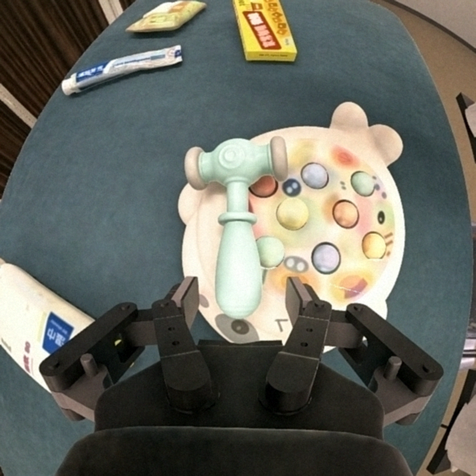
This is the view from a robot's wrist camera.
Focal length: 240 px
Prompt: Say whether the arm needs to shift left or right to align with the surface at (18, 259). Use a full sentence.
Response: The side of the gripper that the surface at (18, 259) is on is the left.

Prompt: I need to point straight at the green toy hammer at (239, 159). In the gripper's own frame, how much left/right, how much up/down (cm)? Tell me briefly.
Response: Go 0.2 cm to the left and 8.3 cm up.

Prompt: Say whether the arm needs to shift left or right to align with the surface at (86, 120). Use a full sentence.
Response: The side of the gripper that the surface at (86, 120) is on is the left.

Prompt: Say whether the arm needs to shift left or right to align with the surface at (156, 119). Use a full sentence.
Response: The side of the gripper that the surface at (156, 119) is on is the left.

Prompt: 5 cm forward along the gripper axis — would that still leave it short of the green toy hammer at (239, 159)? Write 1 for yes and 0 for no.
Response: 0

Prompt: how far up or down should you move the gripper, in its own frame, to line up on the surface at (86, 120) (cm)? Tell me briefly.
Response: Move 17.3 cm up.

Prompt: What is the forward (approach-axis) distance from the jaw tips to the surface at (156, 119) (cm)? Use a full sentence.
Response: The gripper's remaining advance to be level with the surface at (156, 119) is 14.4 cm.

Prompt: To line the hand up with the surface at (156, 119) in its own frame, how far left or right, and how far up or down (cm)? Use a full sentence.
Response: The gripper should go 10.7 cm to the left and 15.4 cm up.

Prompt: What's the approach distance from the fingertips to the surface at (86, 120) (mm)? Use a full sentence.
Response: Along the tool axis, the surface at (86, 120) sits beyond the tool tip by 151 mm.

